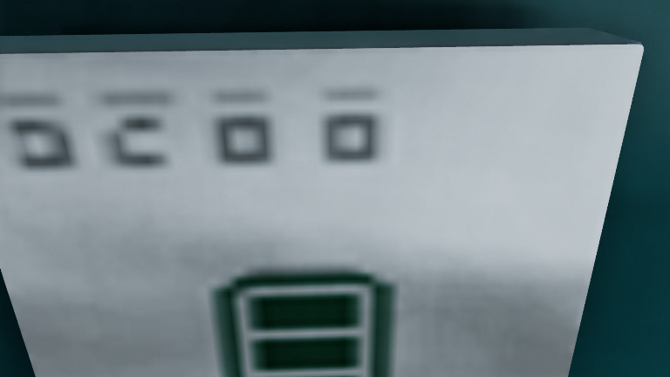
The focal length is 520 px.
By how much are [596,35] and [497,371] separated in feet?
0.16

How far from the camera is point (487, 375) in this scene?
0.252 feet

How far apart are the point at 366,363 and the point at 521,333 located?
0.02 m

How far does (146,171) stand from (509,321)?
0.172 ft

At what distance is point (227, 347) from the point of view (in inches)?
2.88

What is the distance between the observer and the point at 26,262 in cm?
6.6

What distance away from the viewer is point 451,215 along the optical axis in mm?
66

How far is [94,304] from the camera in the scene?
2.73 inches

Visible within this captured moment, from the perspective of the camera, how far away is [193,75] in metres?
0.06

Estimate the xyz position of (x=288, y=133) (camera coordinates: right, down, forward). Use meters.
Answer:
(-0.005, -0.006, 0.060)

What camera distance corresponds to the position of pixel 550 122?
0.200 ft

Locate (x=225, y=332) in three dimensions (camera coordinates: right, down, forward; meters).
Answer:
(-0.015, 0.020, 0.072)

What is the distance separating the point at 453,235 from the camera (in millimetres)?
67

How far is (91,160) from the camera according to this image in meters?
0.06

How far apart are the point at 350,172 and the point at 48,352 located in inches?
1.94

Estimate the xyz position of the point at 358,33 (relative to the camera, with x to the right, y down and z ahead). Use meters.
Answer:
(0.003, -0.019, 0.066)

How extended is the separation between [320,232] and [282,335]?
1.7 cm
